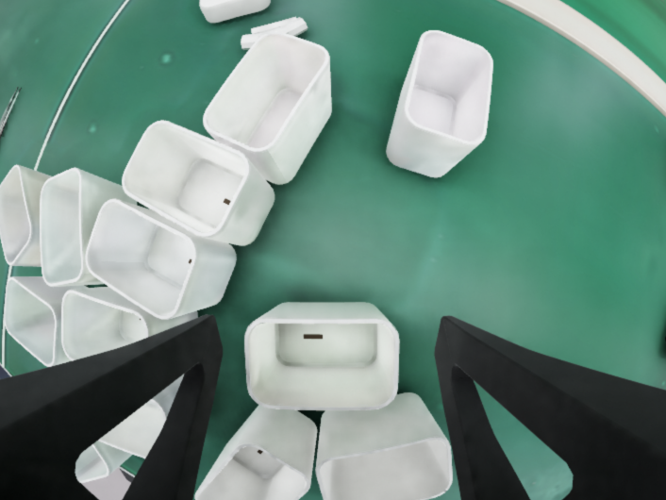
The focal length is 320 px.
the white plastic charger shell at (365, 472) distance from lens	10.9 cm
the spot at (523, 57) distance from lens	13.6 cm
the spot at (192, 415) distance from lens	6.6 cm
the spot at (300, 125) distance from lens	10.3 cm
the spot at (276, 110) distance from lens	13.3 cm
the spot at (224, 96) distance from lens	9.6 cm
